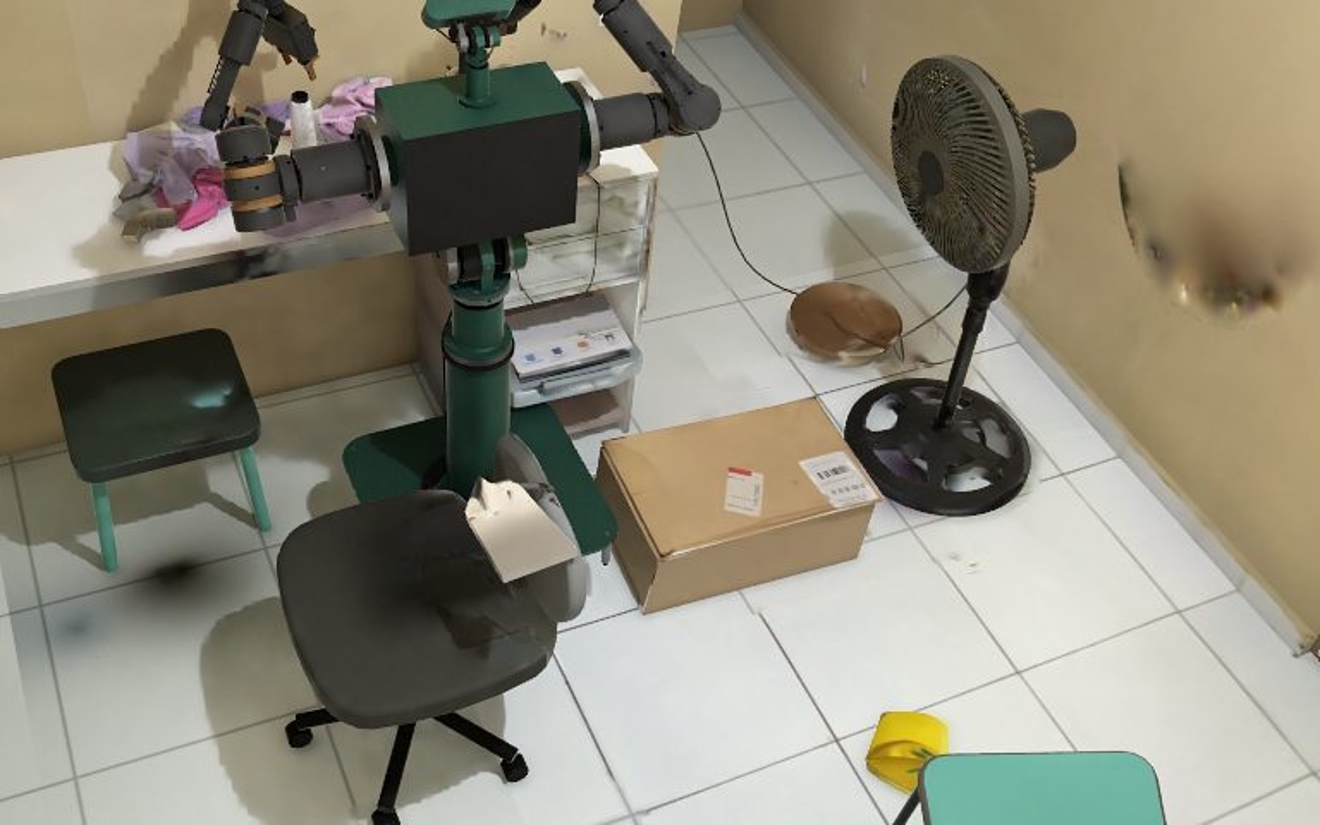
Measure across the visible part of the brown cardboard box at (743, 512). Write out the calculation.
Physical span ~ 40.7 cm
Opposite edges: (720, 417), (762, 584)
Span in pixels = sqrt((762 - 720)**2 + (584 - 417)**2) = 172 px
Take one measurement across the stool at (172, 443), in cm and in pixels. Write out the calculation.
Physical span ~ 38.8 cm
Opposite edges: (73, 469), (261, 420)
Span in pixels = sqrt((261 - 73)**2 + (469 - 420)**2) = 194 px
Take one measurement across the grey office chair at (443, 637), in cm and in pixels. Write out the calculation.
Physical span ~ 52.4 cm
Opposite edges: (316, 693), (585, 576)
Span in pixels = sqrt((585 - 316)**2 + (693 - 576)**2) = 293 px
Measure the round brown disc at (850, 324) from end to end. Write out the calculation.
Physical span ~ 30.8 cm
Opposite edges: (792, 324), (902, 324)
Span in pixels = 902 - 792 = 110 px
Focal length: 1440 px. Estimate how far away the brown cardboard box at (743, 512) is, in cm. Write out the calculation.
Depth = focal length * physical span / span in pixels = 1440 * 40.7 / 172 = 340.7 cm
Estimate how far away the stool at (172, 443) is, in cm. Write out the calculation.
Depth = focal length * physical span / span in pixels = 1440 * 38.8 / 194 = 288.0 cm
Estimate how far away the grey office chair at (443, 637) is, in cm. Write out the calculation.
Depth = focal length * physical span / span in pixels = 1440 * 52.4 / 293 = 257.5 cm
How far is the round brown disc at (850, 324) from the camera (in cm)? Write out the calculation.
Depth = focal length * physical span / span in pixels = 1440 * 30.8 / 110 = 403.2 cm
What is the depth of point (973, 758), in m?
2.535
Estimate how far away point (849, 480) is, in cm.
335.8
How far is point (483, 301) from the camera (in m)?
2.717
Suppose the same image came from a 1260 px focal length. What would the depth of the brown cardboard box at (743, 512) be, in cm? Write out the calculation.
Depth = focal length * physical span / span in pixels = 1260 * 40.7 / 172 = 298.2 cm
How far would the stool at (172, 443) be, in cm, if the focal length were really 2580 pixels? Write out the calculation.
Depth = focal length * physical span / span in pixels = 2580 * 38.8 / 194 = 516.0 cm
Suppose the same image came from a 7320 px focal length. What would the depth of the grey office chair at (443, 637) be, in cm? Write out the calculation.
Depth = focal length * physical span / span in pixels = 7320 * 52.4 / 293 = 1309.1 cm
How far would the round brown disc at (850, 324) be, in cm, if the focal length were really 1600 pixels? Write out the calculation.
Depth = focal length * physical span / span in pixels = 1600 * 30.8 / 110 = 448.0 cm
